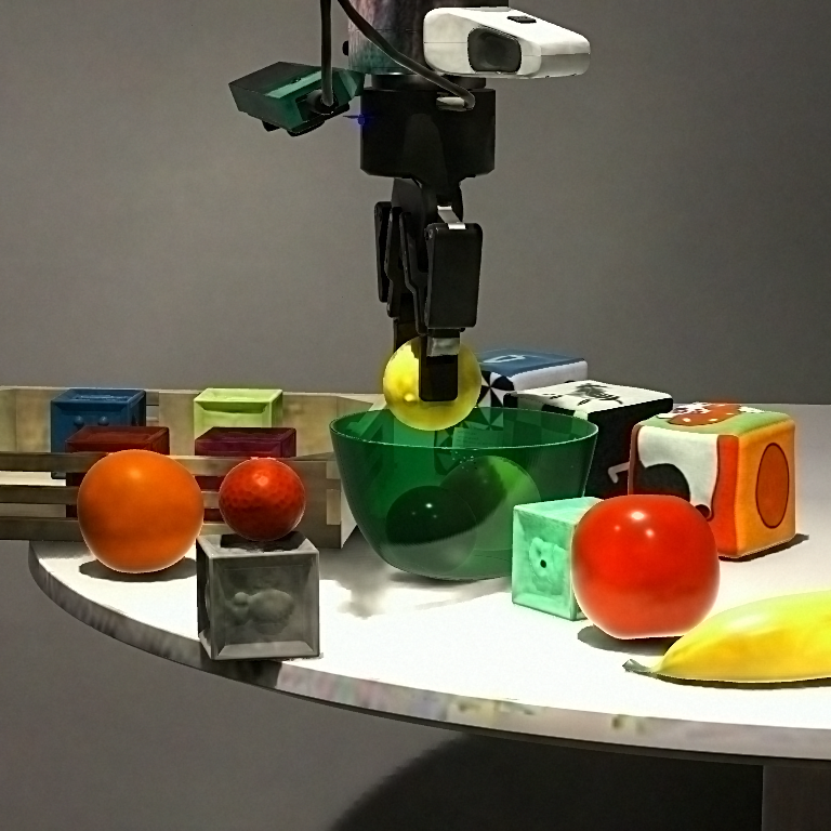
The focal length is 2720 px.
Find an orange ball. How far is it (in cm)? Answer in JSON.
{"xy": [115, 510], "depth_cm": 150.4}
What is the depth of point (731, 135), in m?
2.398
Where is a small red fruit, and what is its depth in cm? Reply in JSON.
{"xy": [249, 506], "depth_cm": 133.8}
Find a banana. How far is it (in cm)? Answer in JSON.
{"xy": [752, 642], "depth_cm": 128.2}
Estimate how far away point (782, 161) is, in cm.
242.0
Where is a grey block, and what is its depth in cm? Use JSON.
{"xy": [237, 593], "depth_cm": 132.9}
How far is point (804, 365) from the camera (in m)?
2.458
